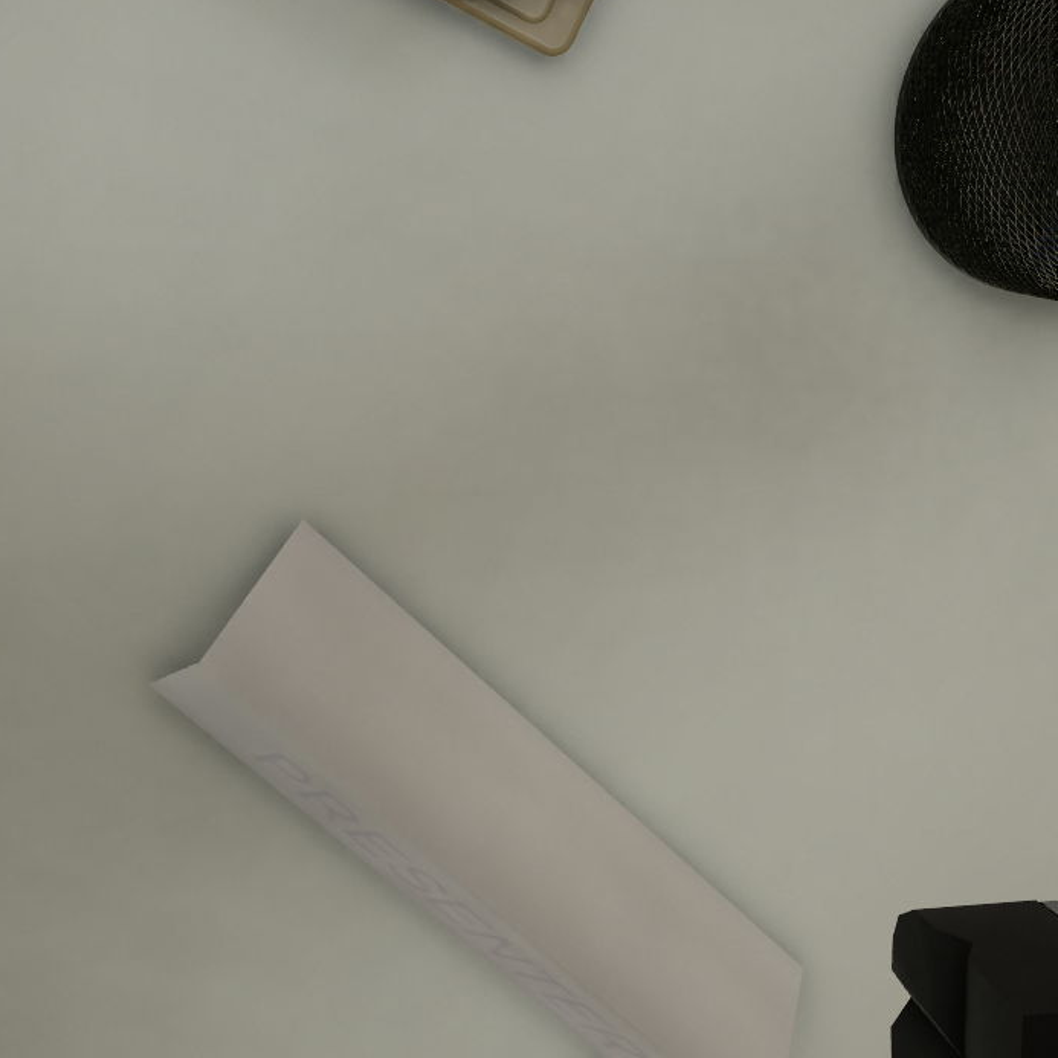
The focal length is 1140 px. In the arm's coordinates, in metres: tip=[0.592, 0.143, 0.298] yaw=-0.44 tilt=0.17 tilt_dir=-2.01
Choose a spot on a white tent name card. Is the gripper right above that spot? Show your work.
White tent name card: pixel (455, 776)
Spot straight below the gripper: (376, 424)
Gap right in the image ≈ 0.019 m
Gap up in the image ≈ -0.086 m
Image right, in the arm's axes = (cos(yaw), sin(yaw)) = (cos(-0.44), sin(-0.44)) = (0.905, -0.426)
Image up, in the arm's axes = (-sin(yaw), cos(yaw)) = (0.426, 0.905)
Move = gap right * image right + gap up * image up = 0.019 * (0.905, -0.426) + (-0.086) * (0.426, 0.905) = (-0.019, -0.086) m
New position = tip + move = (0.592, 0.143) + (-0.019, -0.086) = (0.573, 0.057) m
Length of the move = sqrt((-0.019)^2 + (-0.086)^2) = 0.088 m
Lined up (within 0.02 m)? 0.088 >= 0.02, so no
